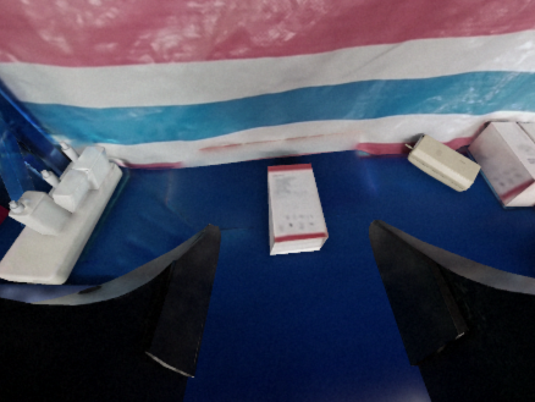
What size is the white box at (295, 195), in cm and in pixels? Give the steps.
Physical span ≈ 12.9 cm
Edge pixels: (293, 164), (299, 251)
Span in the image = sqrt((299 - 293)^2 + (251 - 164)^2) = 87 px
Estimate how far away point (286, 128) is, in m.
0.414
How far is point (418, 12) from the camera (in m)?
0.286
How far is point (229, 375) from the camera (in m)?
0.283
